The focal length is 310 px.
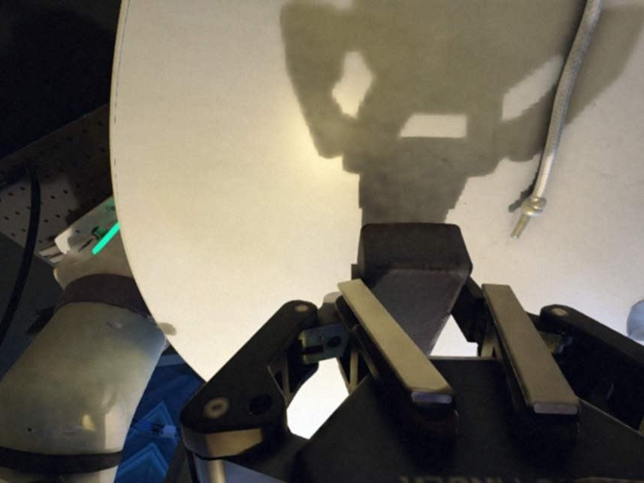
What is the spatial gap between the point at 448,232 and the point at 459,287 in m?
0.03

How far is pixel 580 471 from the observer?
0.188ft

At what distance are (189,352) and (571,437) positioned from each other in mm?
343

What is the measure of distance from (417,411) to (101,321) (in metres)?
0.34

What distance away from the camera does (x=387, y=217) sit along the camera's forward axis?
198 mm

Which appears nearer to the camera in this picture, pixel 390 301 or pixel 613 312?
pixel 390 301

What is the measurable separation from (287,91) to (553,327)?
0.15 m

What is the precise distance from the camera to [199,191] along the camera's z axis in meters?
0.20

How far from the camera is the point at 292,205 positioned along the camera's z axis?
198mm

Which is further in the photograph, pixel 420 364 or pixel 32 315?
pixel 32 315

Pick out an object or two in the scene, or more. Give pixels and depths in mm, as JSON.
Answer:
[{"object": "white cord", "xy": [562, 103], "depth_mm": 136}]

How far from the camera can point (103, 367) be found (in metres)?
0.29

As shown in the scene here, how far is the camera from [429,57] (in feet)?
0.45

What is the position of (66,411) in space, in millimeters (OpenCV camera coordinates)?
(-213, 143, 277)

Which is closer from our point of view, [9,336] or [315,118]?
[315,118]

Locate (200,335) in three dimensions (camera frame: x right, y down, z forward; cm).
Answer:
(-11.7, 9.1, 31.1)

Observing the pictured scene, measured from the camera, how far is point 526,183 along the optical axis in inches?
6.81

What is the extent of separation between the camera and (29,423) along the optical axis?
276mm
